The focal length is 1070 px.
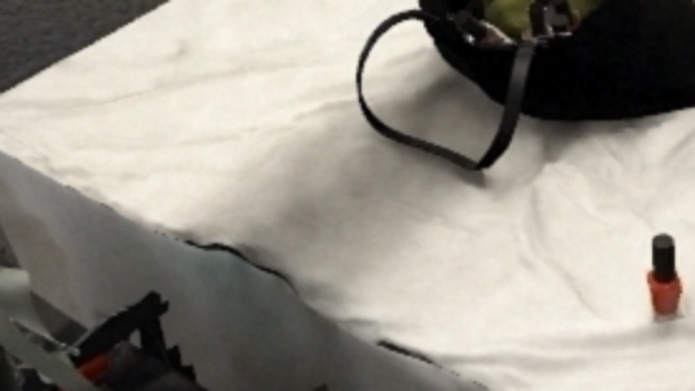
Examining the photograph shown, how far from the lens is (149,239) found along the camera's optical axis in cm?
108.2

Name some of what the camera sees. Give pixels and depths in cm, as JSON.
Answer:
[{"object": "orange red nail polish", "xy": [656, 291], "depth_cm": 78.7}, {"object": "black bag", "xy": [641, 33], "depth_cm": 96.6}]

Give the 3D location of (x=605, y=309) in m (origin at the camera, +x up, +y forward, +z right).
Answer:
(-0.092, 0.844, 0.206)

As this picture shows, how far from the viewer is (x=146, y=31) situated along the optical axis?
1399mm

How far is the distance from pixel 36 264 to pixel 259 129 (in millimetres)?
321

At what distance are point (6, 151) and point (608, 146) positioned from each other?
0.648 metres

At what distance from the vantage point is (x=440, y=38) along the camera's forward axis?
1.095 m

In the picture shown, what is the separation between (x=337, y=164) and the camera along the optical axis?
3.547ft

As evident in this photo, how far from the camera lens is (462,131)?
1.088m

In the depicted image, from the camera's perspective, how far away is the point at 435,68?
1.202 m

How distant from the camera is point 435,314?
0.876 meters

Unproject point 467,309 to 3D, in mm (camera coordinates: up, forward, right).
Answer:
(-93, 872, 98)

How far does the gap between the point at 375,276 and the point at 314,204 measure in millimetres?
129

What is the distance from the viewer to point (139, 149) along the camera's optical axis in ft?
3.827
